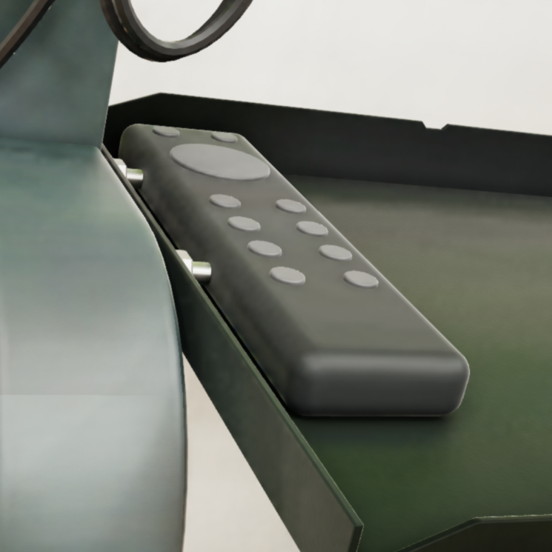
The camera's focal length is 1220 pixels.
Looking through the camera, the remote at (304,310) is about 9.9 inches away.
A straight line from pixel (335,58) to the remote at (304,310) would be 9.8 inches long.
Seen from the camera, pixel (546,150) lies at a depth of 16.6 inches.
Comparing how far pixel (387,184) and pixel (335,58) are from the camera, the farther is pixel (335,58).
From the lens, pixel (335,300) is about 10.2 inches away.
